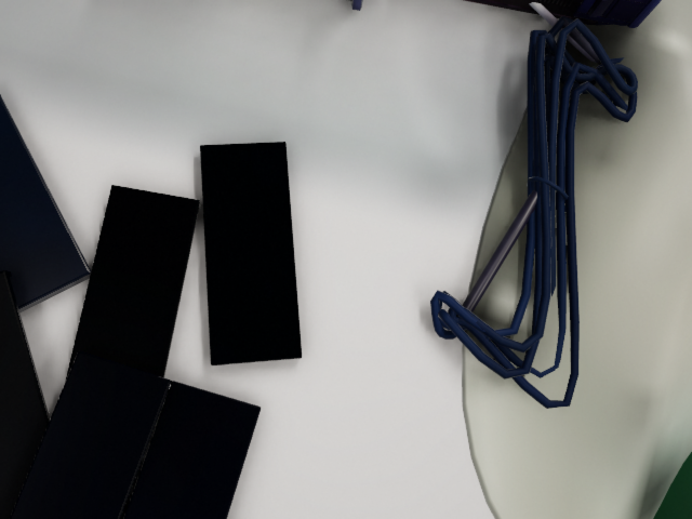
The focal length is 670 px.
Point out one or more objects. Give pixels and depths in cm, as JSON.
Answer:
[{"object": "black block", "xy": [79, 428], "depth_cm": 19.4}]

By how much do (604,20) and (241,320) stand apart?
17.0 centimetres

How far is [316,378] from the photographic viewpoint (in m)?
0.217

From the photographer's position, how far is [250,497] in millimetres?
207

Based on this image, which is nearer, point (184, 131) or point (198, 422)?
point (198, 422)

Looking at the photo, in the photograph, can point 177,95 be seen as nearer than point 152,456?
No

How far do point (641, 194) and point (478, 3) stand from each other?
3.67 inches

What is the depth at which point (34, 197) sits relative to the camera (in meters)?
0.213

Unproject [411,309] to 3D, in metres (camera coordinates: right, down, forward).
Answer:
(0.022, 0.017, 0.225)

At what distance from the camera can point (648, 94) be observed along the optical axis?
9.17 inches

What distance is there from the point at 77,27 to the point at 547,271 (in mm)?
181

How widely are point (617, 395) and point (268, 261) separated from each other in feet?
0.396

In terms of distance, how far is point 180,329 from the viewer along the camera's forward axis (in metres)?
0.215

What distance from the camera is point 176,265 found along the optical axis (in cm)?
21.4

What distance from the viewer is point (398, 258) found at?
0.228m

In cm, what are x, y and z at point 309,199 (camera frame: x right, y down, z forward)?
(-1.2, -2.1, 22.9)

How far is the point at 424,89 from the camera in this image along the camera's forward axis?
0.794ft
